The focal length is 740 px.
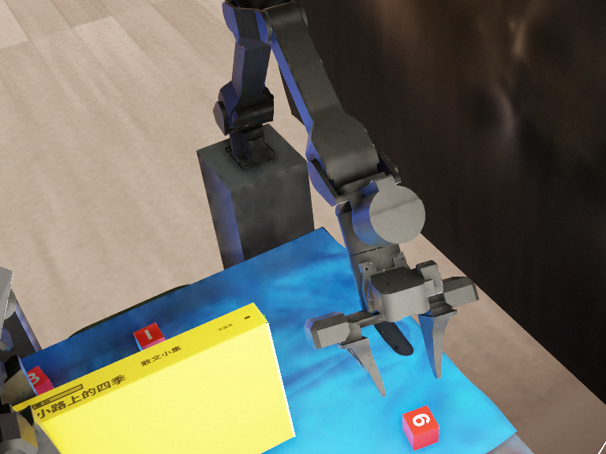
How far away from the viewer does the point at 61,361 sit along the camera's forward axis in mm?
952

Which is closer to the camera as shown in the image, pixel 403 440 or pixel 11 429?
pixel 11 429

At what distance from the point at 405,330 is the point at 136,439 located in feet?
1.195

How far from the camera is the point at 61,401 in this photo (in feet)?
2.249

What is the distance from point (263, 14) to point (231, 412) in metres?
0.435

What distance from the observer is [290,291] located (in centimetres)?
100.5

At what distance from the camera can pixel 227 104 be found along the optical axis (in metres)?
1.130

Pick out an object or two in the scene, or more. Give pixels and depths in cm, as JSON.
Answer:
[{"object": "red cube", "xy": [419, 430], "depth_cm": 78.9}]

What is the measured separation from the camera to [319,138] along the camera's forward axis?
79.4 centimetres

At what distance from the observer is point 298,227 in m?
1.309

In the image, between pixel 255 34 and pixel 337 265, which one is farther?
pixel 337 265

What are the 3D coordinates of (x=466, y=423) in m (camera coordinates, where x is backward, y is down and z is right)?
(-0.824, 0.220, 0.183)

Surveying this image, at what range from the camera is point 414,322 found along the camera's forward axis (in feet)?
3.091

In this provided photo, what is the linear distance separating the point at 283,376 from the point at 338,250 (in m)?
0.229

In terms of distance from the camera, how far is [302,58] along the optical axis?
82.5 centimetres

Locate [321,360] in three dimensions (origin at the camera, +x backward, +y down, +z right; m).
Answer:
(-0.910, 0.163, 0.023)

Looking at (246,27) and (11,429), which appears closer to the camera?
(11,429)

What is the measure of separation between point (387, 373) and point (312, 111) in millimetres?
324
